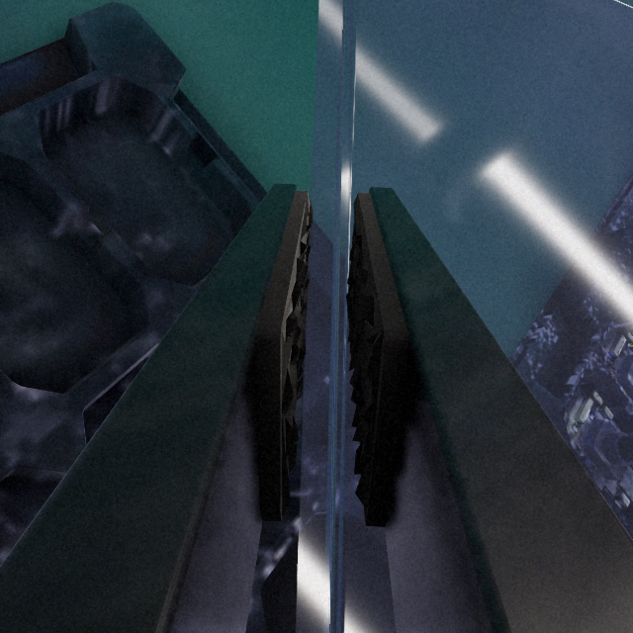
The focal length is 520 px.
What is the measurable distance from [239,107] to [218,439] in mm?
223

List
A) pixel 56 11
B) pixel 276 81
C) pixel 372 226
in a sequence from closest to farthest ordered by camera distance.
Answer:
pixel 372 226 → pixel 56 11 → pixel 276 81

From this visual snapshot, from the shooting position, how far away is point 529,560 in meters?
0.02

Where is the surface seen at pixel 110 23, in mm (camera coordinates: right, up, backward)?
(-74, 105, -185)

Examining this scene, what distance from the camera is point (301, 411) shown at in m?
0.20

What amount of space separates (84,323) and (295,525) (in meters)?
0.10

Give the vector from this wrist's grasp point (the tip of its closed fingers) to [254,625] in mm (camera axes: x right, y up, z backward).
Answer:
(-22, -107, -68)

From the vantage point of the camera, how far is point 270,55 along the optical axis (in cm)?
24.2

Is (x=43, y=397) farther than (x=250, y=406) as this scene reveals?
Yes

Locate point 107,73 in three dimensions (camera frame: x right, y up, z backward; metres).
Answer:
(-0.073, 0.084, -0.180)

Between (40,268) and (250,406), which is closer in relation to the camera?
(250,406)

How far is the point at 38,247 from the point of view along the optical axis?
0.560 ft

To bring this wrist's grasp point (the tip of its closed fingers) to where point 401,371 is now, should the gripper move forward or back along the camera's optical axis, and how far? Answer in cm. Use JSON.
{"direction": "back", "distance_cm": 5.0}

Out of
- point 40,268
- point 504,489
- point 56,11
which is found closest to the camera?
point 504,489

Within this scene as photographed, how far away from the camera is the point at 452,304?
4.6cm

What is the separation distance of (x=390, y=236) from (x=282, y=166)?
7.01 inches

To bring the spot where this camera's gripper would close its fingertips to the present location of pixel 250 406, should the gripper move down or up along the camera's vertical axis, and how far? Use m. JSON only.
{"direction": "down", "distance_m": 0.019}

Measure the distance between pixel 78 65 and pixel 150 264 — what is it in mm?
77

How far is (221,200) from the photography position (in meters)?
0.20

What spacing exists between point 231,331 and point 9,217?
0.533 feet

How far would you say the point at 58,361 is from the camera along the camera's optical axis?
0.543 ft

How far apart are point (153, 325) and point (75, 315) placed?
2.7cm

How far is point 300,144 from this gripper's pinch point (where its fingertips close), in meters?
0.16

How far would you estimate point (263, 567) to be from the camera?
166mm

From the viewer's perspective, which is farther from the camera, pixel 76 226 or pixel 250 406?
pixel 76 226

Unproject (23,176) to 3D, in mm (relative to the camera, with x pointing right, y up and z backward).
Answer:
(-94, 45, -166)

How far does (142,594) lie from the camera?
2.1 cm
